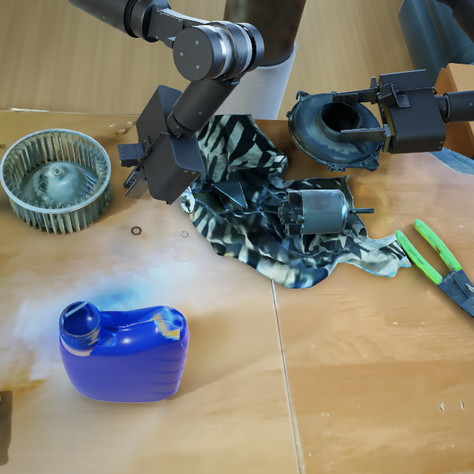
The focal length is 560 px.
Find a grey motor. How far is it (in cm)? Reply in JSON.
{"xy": [311, 220], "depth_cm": 81.4}
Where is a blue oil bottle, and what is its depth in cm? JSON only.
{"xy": [144, 346], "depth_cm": 54.9}
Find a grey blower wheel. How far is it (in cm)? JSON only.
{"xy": [42, 196], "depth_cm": 80.9}
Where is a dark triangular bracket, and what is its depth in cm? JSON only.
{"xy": [225, 189], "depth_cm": 86.8}
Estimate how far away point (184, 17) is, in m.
0.64
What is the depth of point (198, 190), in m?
0.88
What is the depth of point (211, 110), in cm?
70.7
